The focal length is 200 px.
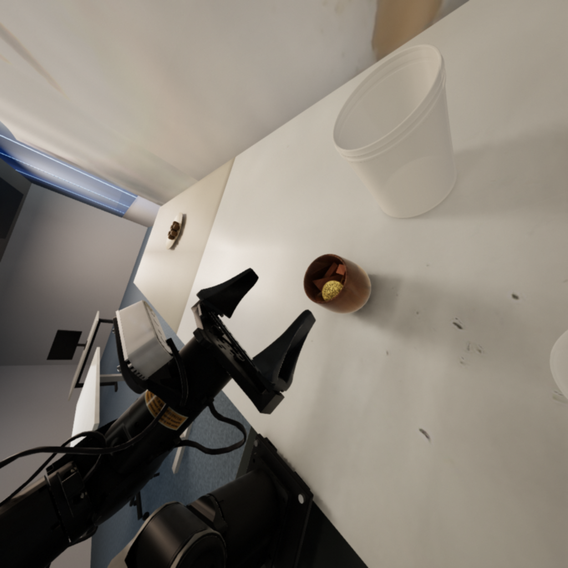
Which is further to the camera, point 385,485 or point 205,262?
point 205,262

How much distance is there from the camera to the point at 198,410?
0.639ft

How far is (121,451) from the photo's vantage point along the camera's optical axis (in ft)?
0.566

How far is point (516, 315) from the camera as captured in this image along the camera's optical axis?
0.614ft

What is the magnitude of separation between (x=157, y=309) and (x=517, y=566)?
48.79 inches

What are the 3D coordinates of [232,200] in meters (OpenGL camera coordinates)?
(-0.188, 0.305, -0.726)

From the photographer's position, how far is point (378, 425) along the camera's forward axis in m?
0.241

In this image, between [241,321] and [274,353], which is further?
[241,321]

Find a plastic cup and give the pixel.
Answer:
(413, 125)

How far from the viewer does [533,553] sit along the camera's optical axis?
151 mm

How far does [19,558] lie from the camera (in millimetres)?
131

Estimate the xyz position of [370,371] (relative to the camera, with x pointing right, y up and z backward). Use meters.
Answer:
(0.114, -0.115, -0.262)

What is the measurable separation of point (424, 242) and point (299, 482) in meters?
0.368

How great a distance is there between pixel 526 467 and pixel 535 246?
7.59 inches

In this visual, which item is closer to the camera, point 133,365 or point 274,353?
point 133,365

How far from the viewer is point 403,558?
198mm

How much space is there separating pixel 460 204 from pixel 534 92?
5.22 inches

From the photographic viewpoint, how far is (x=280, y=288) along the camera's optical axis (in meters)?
0.426
